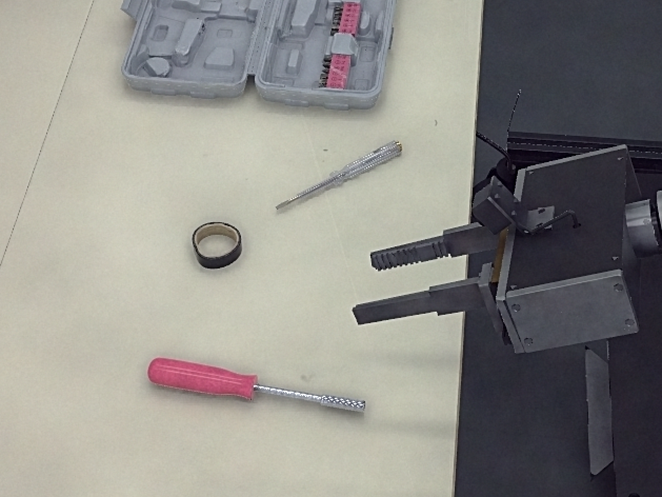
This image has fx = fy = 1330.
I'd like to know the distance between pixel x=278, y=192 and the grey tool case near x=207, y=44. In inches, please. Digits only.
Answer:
8.2
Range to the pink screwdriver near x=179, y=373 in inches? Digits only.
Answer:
41.1
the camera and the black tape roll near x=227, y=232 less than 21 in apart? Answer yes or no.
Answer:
No
